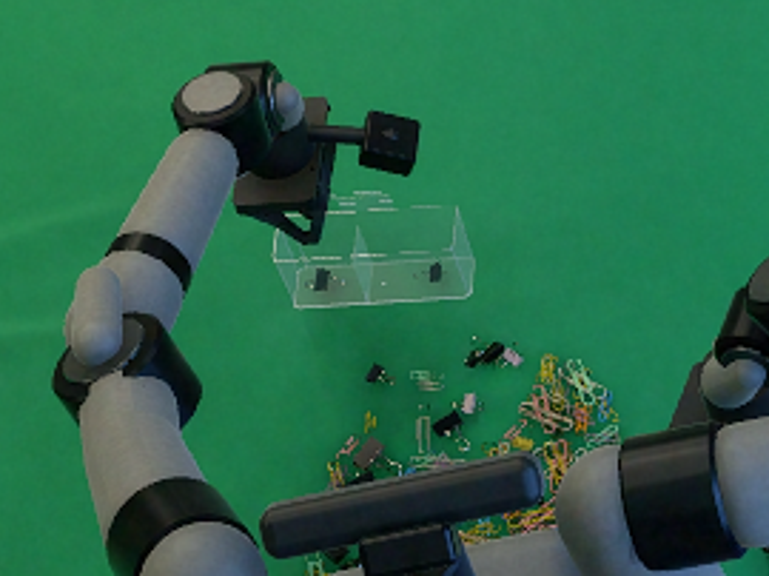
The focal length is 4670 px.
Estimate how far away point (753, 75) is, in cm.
374.3
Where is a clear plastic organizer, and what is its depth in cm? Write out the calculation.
Location: (422, 252)
Edge pixels: (273, 253), (466, 241)
Size in the image = √((466 − 273)² + (253 − 241)²) = 193 px
True size ≈ 15.5 cm
Depth = focal length × true size / size in the image = 4670 × 15.5 / 193 = 375.1 cm
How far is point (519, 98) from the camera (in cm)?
378.8
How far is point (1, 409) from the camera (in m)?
3.714
